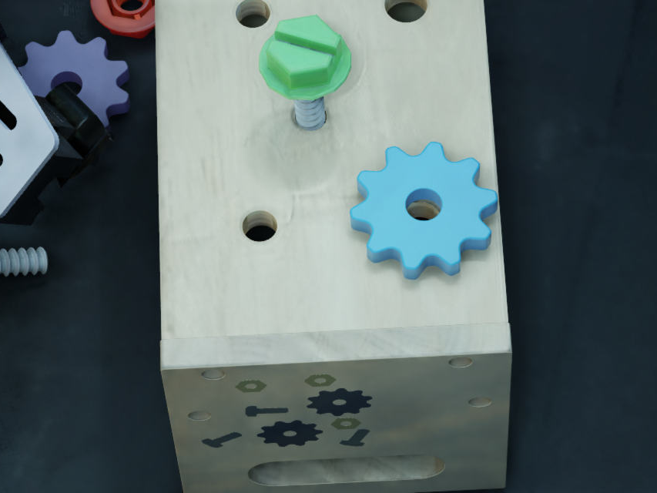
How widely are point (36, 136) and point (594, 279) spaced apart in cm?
24.9

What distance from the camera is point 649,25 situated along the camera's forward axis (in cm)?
133.3

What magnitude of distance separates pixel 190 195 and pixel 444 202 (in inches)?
3.72

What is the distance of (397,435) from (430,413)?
2.3cm

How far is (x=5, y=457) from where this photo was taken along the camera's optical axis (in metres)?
1.248

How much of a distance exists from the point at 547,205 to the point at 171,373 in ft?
0.762

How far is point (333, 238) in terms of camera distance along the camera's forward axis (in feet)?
3.760

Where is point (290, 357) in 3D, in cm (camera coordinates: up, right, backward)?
(-4.0, -1.4, -112.4)

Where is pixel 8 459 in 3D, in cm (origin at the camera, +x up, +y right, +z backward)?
(-8.5, -12.8, -124.8)

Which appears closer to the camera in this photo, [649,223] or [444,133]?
[444,133]

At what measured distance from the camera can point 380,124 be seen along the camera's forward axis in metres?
1.168

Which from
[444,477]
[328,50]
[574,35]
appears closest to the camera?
[328,50]

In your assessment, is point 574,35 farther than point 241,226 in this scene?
Yes

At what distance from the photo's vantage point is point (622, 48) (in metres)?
1.328

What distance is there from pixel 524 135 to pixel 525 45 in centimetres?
4.5

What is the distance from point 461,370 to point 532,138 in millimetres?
200

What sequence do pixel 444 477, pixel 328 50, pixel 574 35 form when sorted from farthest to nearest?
pixel 574 35 → pixel 444 477 → pixel 328 50

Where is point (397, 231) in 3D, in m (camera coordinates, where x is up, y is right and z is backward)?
(0.005, 0.025, -1.137)

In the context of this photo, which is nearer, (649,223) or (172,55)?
(172,55)

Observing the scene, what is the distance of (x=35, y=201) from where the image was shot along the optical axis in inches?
47.16

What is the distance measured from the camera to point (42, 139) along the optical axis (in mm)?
1172

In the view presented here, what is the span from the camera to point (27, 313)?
1.277m

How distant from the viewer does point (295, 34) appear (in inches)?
44.56
